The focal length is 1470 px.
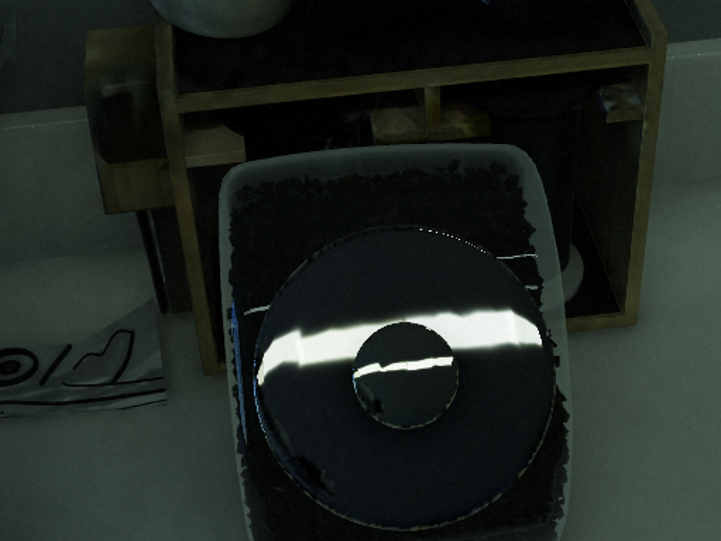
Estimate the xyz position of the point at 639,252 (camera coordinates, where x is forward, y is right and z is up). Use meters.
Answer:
(0.828, 0.158, 0.010)

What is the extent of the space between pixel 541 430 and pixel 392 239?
10.2 cm

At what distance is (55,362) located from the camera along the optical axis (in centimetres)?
84.3

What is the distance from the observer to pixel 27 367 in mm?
841

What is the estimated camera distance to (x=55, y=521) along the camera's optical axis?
0.774 metres

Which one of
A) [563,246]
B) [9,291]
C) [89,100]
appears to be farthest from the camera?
[9,291]

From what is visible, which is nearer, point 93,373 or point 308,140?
point 308,140

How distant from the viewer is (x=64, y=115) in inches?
34.61

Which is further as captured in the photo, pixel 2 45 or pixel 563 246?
pixel 563 246

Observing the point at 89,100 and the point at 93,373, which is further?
the point at 93,373

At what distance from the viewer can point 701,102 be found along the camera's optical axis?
924 millimetres

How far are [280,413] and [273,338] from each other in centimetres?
3.2

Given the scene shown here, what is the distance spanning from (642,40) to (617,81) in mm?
44

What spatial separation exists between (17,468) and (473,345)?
309 millimetres

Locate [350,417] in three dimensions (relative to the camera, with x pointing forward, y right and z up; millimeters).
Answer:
(615, -4, -61)

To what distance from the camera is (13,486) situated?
0.794m

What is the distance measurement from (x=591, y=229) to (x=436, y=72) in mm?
225

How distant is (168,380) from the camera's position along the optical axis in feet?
2.788

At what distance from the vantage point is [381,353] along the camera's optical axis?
596 mm

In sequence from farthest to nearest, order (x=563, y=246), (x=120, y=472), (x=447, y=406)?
1. (x=563, y=246)
2. (x=120, y=472)
3. (x=447, y=406)

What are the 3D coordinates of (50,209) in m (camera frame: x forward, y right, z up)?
(0.913, -0.192, 0.038)

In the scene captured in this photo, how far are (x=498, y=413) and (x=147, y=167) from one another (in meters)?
0.263

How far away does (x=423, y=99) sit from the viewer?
0.751m
